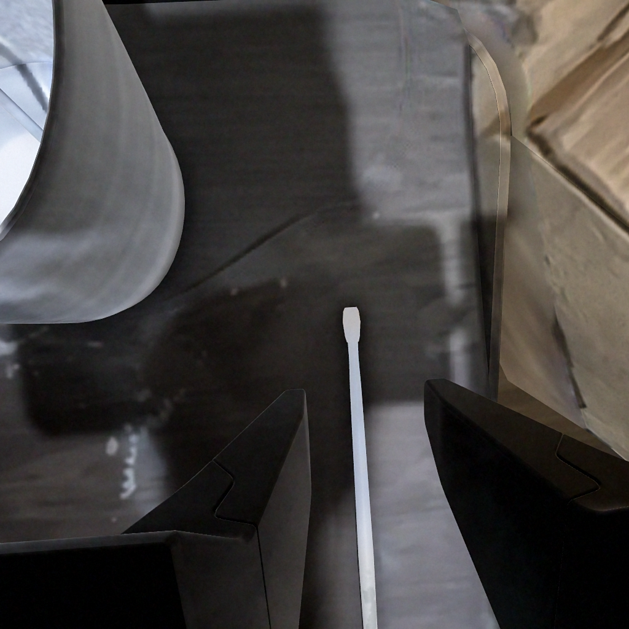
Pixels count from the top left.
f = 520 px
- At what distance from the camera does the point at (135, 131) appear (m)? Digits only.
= 0.11
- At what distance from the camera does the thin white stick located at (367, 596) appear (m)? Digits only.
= 0.19
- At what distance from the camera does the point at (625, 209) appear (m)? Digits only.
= 0.20
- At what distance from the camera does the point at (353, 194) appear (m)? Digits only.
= 0.19
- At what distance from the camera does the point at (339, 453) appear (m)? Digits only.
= 0.19
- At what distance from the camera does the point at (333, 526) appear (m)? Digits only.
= 0.19
